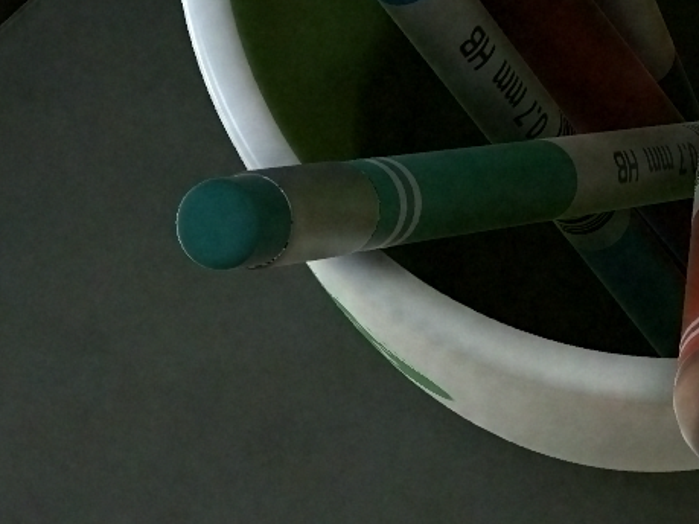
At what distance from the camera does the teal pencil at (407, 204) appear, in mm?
roughly 344 mm
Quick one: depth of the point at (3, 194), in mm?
roughly 505 mm
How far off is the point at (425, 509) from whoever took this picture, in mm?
roughly 498 mm
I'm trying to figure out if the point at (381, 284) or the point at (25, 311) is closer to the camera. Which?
the point at (381, 284)
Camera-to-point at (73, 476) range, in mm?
roughly 500 mm
